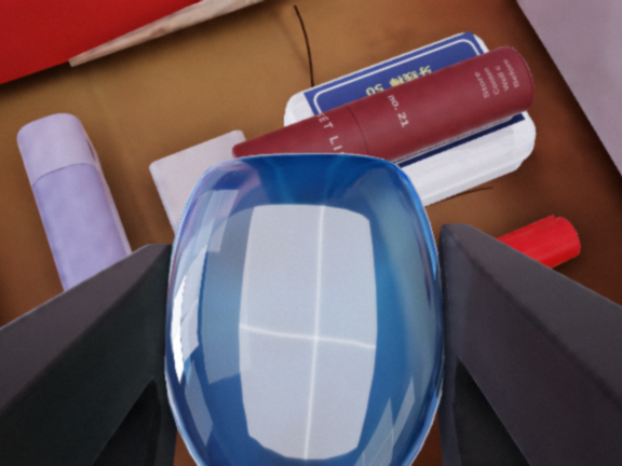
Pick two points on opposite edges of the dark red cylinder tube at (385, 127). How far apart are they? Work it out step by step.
Real size ≈ 2.2 cm
Edges: (373, 93), (398, 160)
Size in pixels = √((398 - 373)² + (160 - 93)²) = 72 px
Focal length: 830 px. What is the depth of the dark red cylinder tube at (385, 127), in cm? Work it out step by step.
Depth = focal length × real size / size in pixels = 830 × 2.2 / 72 = 25.4 cm
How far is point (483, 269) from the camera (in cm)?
6.3
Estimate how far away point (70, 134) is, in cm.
26.3
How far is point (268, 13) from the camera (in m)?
0.322
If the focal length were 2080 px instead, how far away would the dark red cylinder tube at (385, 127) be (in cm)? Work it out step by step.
Depth = focal length × real size / size in pixels = 2080 × 2.2 / 72 = 63.6 cm
